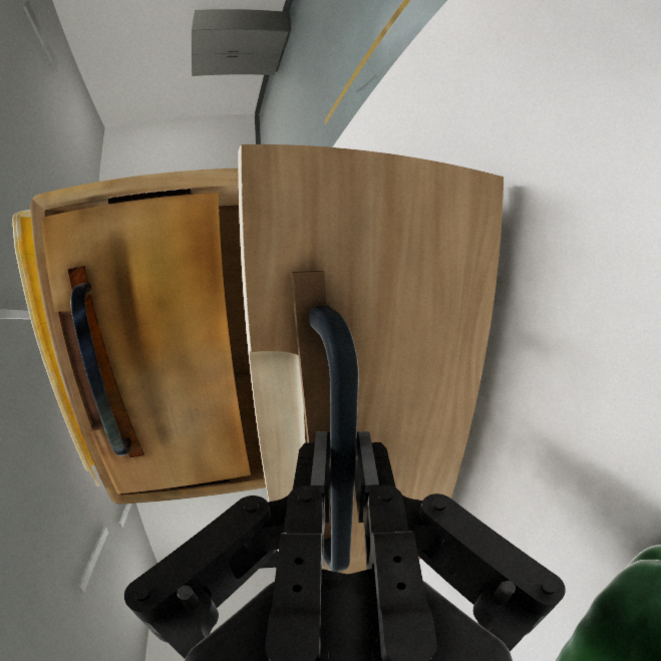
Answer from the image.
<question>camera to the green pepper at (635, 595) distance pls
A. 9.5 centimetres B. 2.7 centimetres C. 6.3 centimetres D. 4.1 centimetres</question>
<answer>C</answer>
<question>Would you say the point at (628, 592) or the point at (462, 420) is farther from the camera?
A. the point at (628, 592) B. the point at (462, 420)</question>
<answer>B</answer>
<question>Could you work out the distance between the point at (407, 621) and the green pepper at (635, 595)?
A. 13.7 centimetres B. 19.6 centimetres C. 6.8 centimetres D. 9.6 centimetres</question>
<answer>D</answer>
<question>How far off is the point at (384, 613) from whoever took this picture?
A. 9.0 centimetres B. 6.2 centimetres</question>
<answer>B</answer>
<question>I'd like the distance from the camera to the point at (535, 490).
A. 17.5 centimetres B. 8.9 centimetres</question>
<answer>A</answer>
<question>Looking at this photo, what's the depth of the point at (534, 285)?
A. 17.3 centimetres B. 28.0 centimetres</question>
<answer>A</answer>
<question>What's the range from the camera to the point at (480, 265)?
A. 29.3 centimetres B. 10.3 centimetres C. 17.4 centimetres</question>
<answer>C</answer>
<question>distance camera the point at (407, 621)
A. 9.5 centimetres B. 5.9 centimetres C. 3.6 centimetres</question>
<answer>B</answer>
